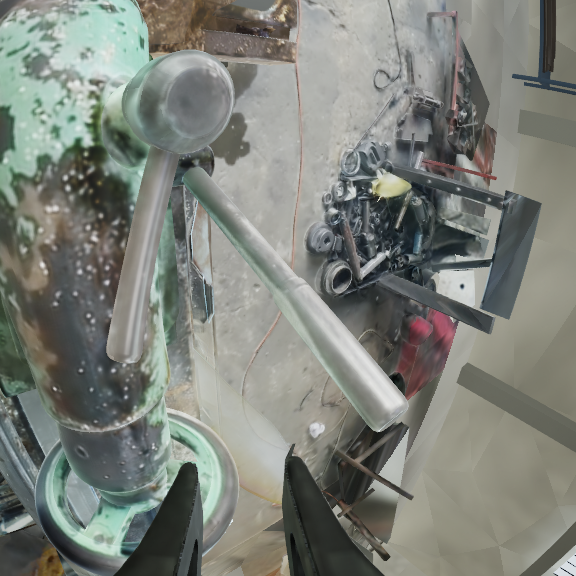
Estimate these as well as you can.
**Question:** Lateral offset direction of point (78, 144) relative to the TCP: left or right?
**Answer:** left

**Question:** How far forward until the jaws are level with point (37, 127) (cm)?
**Answer:** 3.2

**Question:** How far sideways must you move the gripper to be aligned with point (37, 127) (cm)?
**Answer:** 5.1 to the left

**Question:** Up or down relative to the camera picture to get the arm pointing at point (127, 472)?
**Answer:** down

**Question:** How far sideways must you move the gripper to be aligned with point (127, 472) (cm)?
**Answer:** 5.0 to the left

**Question:** How far ahead of the fingertips, along the gripper's axis, is point (78, 144) (cm)?
**Answer:** 3.7

**Question:** Tool tip moves 2cm along its heading. Still short of point (127, 472) afterwards?
**Answer:** Yes.

